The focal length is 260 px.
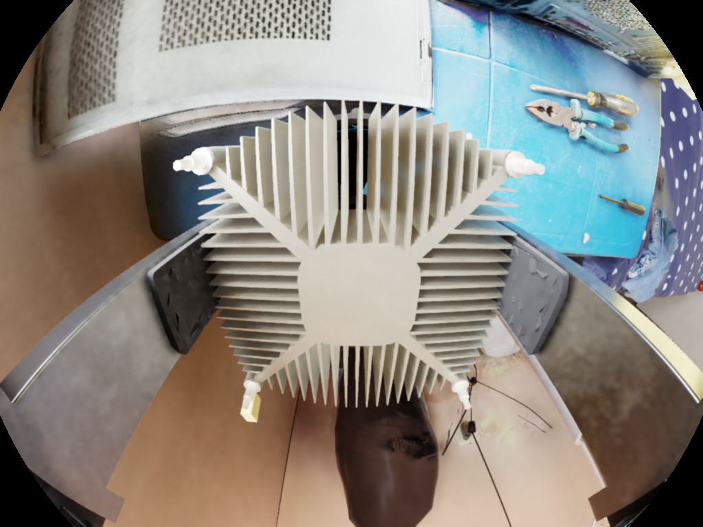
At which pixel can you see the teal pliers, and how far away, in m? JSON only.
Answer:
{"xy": [563, 117], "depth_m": 0.186}

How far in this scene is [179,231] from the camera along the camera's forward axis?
25.9 centimetres

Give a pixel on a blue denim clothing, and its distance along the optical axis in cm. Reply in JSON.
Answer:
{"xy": [635, 287], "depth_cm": 44.8}

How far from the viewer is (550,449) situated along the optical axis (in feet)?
2.365

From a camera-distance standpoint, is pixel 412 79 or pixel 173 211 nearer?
pixel 412 79

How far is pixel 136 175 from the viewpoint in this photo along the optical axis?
22.9cm

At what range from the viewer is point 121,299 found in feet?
0.113

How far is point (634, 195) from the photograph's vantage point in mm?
223

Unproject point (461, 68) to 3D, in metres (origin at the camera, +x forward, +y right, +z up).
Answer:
(0.187, 0.103, 0.184)

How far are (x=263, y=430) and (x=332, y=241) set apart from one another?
2.589 ft

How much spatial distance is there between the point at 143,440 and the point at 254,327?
0.329 m

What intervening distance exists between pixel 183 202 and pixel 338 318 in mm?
266

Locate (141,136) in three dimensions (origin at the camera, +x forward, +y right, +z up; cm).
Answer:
(20.8, -23.8, 14.4)

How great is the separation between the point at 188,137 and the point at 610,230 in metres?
0.553

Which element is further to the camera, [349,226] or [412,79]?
[412,79]

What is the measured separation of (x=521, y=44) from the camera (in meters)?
0.165

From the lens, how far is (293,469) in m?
0.777

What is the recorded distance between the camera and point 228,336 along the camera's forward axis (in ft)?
0.237

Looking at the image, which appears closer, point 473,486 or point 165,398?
point 165,398
